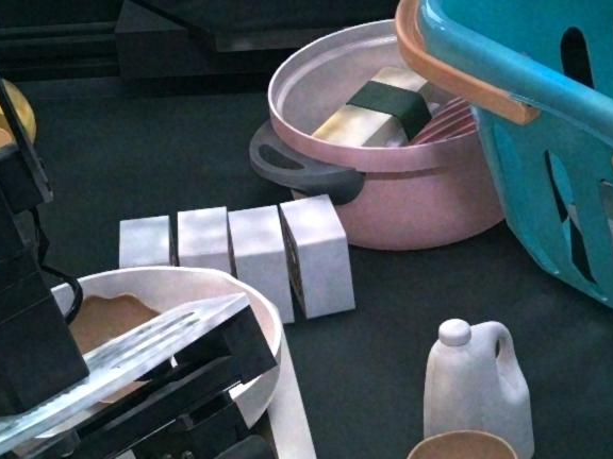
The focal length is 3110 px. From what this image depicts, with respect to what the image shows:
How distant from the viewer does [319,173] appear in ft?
4.24

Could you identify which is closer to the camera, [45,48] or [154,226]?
[154,226]

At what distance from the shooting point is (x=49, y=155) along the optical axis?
1.43m

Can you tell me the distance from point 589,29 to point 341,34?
128 millimetres

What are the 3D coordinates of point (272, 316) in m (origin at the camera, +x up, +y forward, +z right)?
(-0.033, 1.168, -0.013)

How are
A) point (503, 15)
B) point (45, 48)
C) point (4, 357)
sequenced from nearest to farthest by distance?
point (4, 357)
point (503, 15)
point (45, 48)

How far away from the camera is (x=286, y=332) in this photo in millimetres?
1280

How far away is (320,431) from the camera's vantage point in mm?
1217

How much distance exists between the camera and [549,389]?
122.4 cm

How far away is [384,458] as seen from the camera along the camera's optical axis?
119.7 centimetres

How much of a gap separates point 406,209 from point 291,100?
0.286 feet

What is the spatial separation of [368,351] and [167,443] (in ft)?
1.00

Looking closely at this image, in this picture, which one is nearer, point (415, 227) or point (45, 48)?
point (415, 227)

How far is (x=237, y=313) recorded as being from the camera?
3.187 feet

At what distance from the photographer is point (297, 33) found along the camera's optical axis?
140.6cm

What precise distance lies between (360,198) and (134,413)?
1.223 feet

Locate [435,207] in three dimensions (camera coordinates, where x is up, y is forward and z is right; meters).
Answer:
(0.009, 1.303, 0.054)
